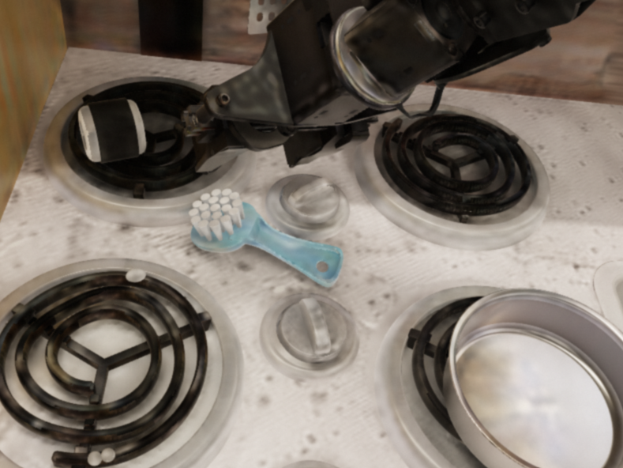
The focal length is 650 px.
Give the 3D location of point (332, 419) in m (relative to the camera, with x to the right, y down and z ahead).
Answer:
(0.010, 0.091, 0.321)

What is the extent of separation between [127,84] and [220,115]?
0.696 ft

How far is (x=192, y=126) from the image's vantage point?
268mm

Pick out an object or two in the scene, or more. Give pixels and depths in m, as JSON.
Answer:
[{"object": "light blue brush", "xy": [211, 230], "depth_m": 0.371}, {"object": "stove knob", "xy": [302, 334], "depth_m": 0.335}, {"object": "silver metal pot", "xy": [597, 430], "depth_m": 0.315}]

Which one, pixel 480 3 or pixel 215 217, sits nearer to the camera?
pixel 480 3

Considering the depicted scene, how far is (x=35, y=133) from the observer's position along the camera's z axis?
16.58 inches

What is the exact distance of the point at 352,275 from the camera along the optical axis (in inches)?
15.04

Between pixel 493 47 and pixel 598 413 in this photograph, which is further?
pixel 598 413

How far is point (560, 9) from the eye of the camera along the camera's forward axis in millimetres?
165

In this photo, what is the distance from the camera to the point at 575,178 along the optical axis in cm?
47.1

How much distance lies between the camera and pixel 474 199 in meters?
0.415

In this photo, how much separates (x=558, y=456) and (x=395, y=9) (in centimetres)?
21.4

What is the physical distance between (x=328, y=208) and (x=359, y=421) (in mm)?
131

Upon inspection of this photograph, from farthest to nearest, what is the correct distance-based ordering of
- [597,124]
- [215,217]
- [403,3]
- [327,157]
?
[597,124] → [327,157] → [215,217] → [403,3]

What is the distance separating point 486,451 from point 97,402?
0.570 feet

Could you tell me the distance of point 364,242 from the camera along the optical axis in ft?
1.314

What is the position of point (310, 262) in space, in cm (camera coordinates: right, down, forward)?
(-0.1, 1.7, 38.0)

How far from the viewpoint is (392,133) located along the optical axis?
446 millimetres
